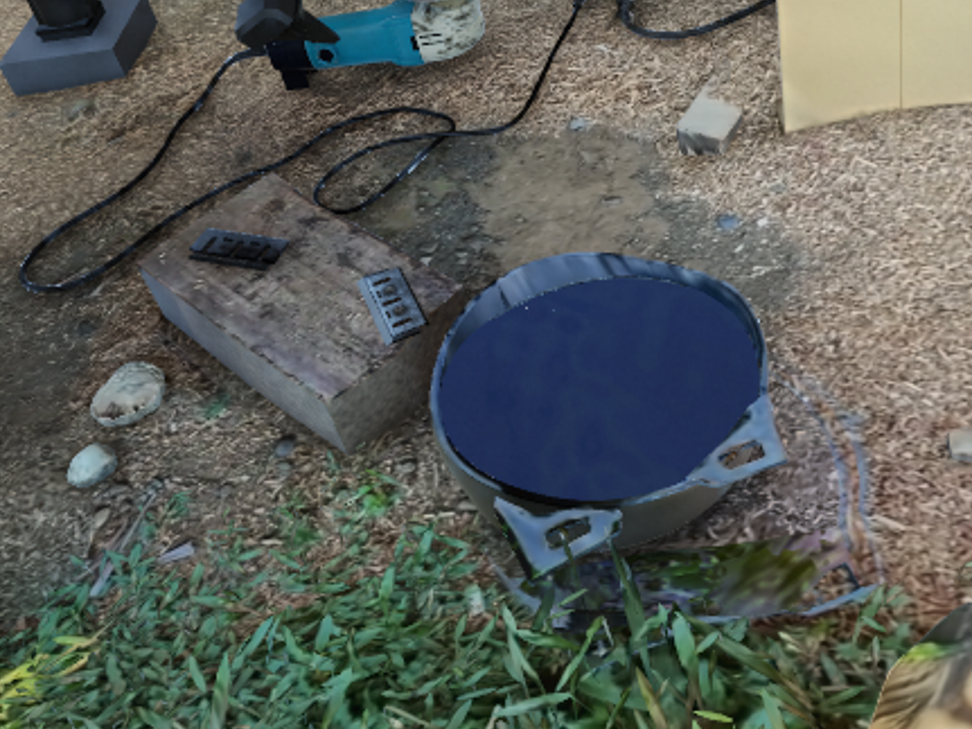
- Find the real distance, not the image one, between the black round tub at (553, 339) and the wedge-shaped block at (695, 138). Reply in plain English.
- Roughly 30.2 cm in a straight line.
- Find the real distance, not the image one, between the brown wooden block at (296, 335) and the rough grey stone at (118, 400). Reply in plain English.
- Roughly 16.5 cm in a straight line.
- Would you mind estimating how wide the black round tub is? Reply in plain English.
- roughly 23.7 cm
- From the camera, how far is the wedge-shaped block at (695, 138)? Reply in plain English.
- Depth: 104.3 cm.
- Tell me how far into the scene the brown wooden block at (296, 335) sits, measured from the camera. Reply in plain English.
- Depth: 87.3 cm.
